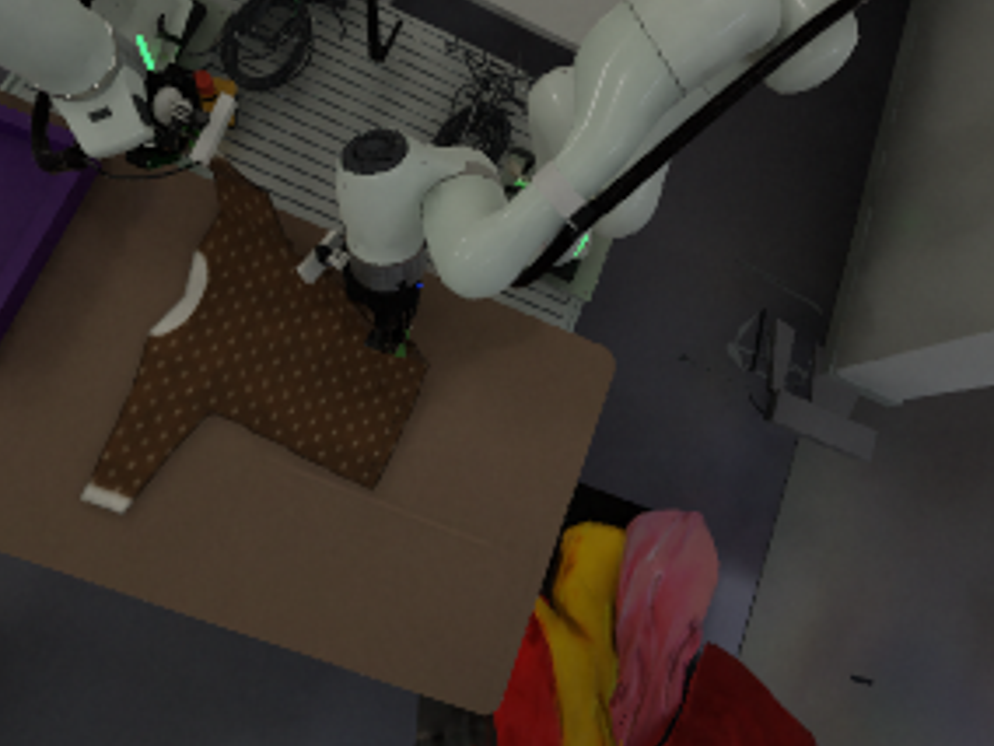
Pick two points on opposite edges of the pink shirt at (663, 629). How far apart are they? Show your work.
Actual span ~ 48.1 cm
Edge pixels: (656, 745), (671, 511)
Span in the image = sqrt((671 - 656)**2 + (745 - 511)**2) = 234 px
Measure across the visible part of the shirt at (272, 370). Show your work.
Actual span ~ 39.6 cm
Edge pixels: (154, 325), (405, 421)
Span in the image = sqrt((405 - 154)**2 + (421 - 325)**2) = 269 px
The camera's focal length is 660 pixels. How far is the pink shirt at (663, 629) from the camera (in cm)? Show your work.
Depth = focal length * actual span / span in the image = 660 * 48.1 / 234 = 135.7 cm
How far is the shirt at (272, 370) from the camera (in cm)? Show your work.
Depth = focal length * actual span / span in the image = 660 * 39.6 / 269 = 97.2 cm
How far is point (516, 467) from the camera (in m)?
1.054
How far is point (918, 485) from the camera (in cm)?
220.7
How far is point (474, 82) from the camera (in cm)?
134.0
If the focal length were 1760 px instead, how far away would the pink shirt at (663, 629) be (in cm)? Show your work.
Depth = focal length * actual span / span in the image = 1760 * 48.1 / 234 = 361.8 cm
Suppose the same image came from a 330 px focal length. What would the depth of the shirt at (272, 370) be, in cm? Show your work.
Depth = focal length * actual span / span in the image = 330 * 39.6 / 269 = 48.6 cm
